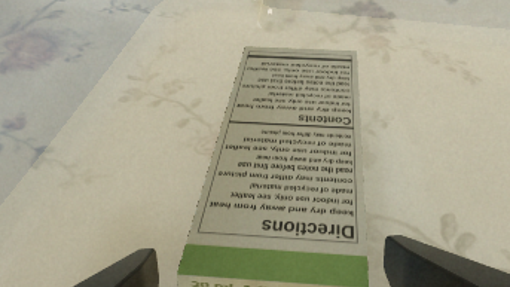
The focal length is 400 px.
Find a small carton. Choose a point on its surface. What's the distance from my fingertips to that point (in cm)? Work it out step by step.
Where the fingertips would meet: at (271, 260), depth: about 10.8 cm
Small carton: at (275, 167), depth: about 11.7 cm
Ahead = object depth - fingertip depth = 11.7 - 10.8 = 0.9 cm
Right of the fingertips: about 0.1 cm
Down from the fingertips: about -2.5 cm
Total distance = sqrt(ahead^2 + right^2 + down^2) = sqrt(0.9^2 + 0.1^2 + (-2.5)^2) = 2.7 cm
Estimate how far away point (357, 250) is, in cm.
9.9
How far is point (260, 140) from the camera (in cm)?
12.5
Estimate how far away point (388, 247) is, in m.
0.104
